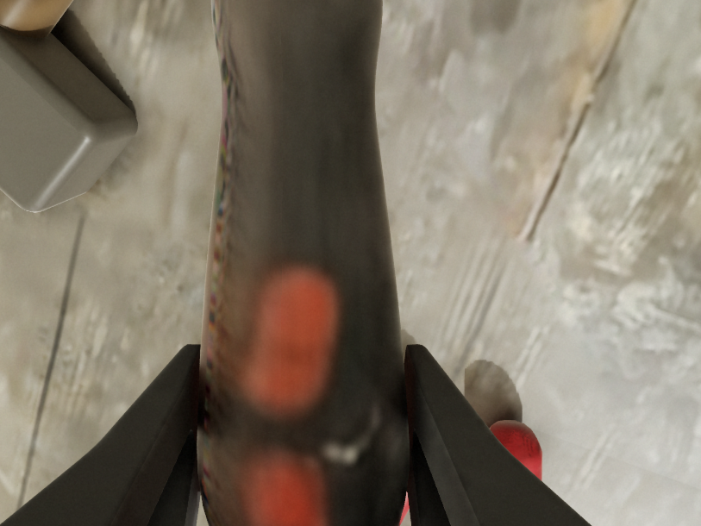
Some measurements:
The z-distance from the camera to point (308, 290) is 88 mm.
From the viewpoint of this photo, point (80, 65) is 195 mm away.
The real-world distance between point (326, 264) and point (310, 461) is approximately 29 mm.
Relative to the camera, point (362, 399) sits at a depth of 94 mm.
